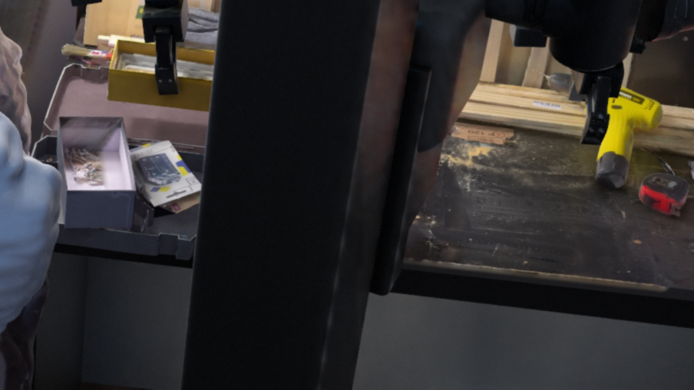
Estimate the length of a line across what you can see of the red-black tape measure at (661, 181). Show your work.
Actual size ≈ 6.4 cm
Endpoints: (642, 181), (687, 181)
Size in the image = 687 - 642 = 45 px
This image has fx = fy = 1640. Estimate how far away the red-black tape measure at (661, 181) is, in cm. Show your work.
Distance = focal length * actual size / size in the image = 1640 * 6.4 / 45 = 233.2 cm
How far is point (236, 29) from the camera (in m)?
1.507
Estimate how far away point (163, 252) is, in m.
2.121
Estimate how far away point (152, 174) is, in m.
2.200
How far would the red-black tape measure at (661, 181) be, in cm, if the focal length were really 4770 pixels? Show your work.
Distance = focal length * actual size / size in the image = 4770 * 6.4 / 45 = 678.4 cm
